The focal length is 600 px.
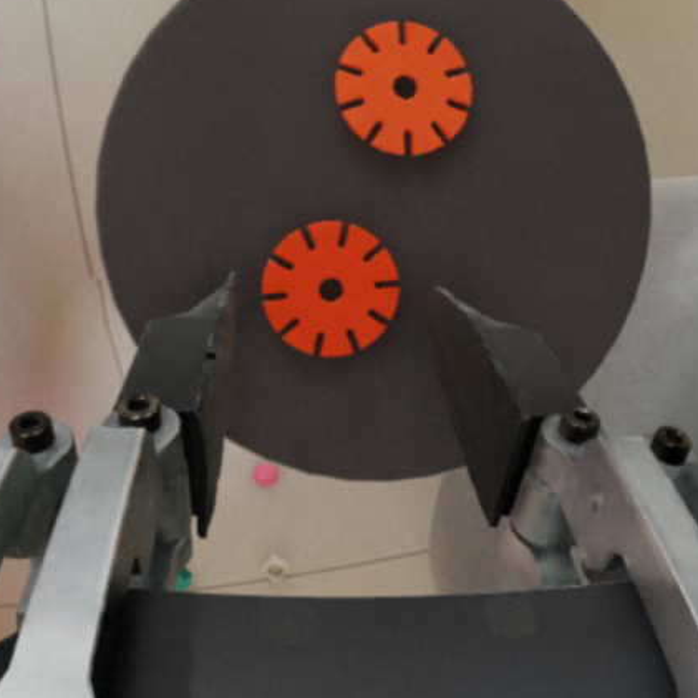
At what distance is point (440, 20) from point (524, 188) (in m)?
0.047

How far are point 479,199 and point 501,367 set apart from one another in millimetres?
70

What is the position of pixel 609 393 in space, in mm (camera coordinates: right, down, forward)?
(160, 26, 346)

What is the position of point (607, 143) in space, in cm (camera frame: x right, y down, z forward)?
(7.0, -5.5, 14.6)

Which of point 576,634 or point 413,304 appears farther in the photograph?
point 413,304

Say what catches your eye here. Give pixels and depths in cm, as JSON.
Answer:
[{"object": "stool", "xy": [181, 191], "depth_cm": 13.5}, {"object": "orange notched disc", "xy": [378, 92], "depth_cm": 13.3}]

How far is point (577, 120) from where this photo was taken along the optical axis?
143 mm

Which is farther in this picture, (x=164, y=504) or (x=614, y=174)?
(x=614, y=174)

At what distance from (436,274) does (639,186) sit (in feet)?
0.212

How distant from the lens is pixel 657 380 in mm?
329

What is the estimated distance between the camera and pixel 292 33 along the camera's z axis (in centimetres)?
12.9

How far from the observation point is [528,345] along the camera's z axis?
0.097 m

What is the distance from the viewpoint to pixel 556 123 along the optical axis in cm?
14.3

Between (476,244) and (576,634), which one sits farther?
(476,244)

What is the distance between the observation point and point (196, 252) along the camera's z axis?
0.139 m

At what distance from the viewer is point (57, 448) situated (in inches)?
2.49

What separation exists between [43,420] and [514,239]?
12.2 cm

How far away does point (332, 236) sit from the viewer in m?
0.140
